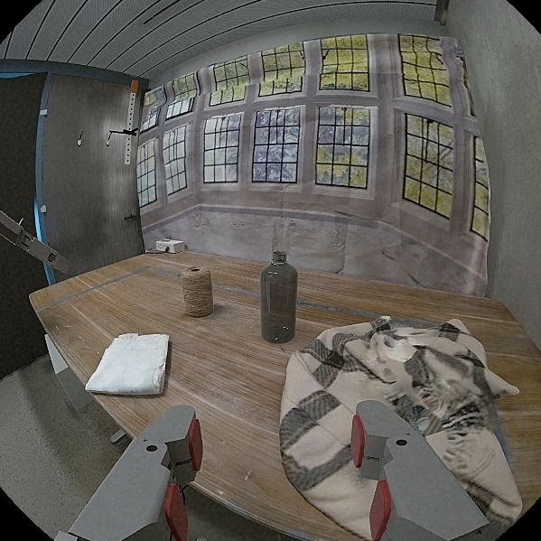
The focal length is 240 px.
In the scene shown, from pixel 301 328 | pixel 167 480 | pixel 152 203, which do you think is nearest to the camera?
pixel 167 480

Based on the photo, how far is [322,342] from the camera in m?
0.411

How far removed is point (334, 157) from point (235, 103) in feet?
1.521

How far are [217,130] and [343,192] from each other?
56.0 cm

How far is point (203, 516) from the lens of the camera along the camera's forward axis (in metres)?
0.600

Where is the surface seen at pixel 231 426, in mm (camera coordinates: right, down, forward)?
(-50, 200, 264)

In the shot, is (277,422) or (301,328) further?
(301,328)

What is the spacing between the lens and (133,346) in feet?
1.268

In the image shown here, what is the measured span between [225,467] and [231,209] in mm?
847

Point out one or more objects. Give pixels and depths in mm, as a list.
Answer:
- dark grey bottle (282, 318): 419 mm
- brown twine spool (201, 286): 510 mm
- white folded cloth (125, 368): 328 mm

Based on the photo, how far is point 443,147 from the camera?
545 mm

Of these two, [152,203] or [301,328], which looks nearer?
[301,328]

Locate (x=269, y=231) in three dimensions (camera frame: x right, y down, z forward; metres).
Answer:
(-0.003, -0.141, 0.877)

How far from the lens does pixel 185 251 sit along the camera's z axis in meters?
1.099

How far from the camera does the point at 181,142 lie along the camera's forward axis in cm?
94.5

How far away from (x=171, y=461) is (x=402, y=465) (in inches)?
4.48

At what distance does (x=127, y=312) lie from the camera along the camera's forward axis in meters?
0.534

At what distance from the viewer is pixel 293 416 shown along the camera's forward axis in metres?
0.261
